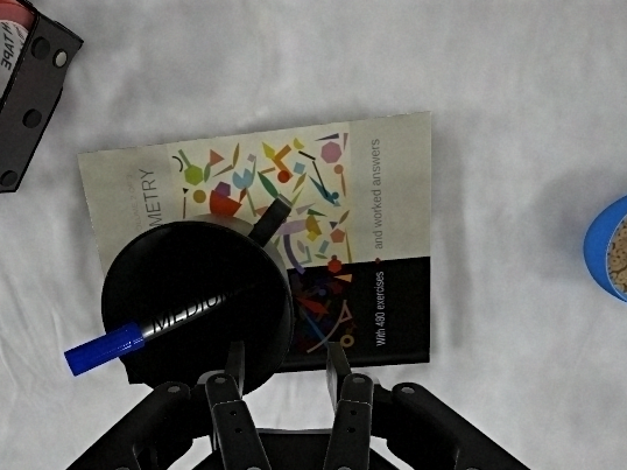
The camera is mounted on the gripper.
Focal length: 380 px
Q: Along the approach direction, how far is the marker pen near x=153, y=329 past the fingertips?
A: Still 4.7 cm.
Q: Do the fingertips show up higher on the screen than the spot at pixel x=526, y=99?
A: No.
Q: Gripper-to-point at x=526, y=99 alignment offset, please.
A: It needs 19.9 cm to the right and 15.4 cm up.
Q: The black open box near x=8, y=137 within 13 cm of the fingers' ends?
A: no
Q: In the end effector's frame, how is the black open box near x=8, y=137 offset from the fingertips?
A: The fingertips will meet the black open box near x=8, y=137 after a gripper-frame move of 21.3 cm to the left, 12.4 cm up and 12.9 cm forward.
